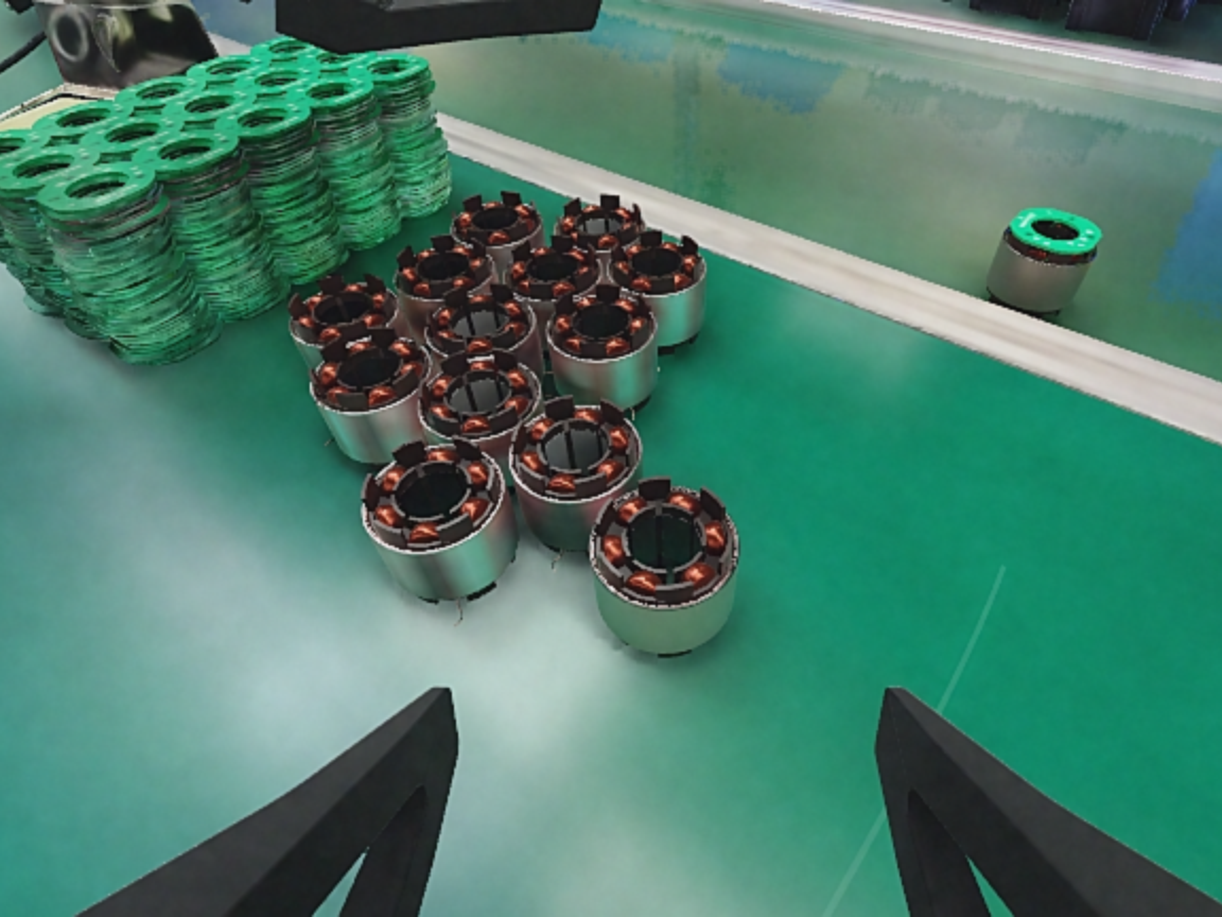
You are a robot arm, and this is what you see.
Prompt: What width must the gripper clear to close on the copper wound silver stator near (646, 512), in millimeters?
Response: 43 mm

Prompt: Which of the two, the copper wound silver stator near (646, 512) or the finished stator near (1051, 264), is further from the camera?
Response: the finished stator

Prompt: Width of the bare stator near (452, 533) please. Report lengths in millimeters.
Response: 43 mm

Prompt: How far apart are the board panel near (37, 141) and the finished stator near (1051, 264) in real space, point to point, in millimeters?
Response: 482 mm

